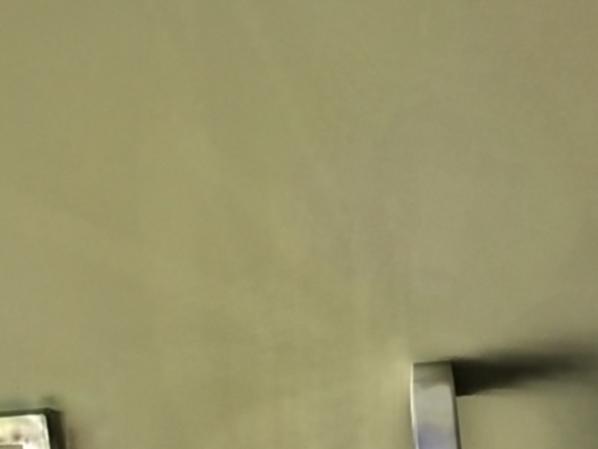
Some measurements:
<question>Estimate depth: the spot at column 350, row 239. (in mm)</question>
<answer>175 millimeters</answer>
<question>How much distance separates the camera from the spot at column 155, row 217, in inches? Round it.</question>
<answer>7 inches</answer>
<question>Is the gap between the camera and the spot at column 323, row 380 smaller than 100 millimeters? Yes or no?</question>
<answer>no</answer>
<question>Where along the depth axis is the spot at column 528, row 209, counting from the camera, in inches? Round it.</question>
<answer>7 inches</answer>
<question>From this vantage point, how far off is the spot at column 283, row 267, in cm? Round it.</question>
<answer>18 centimeters</answer>
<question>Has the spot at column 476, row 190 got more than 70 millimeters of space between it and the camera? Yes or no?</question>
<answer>yes</answer>
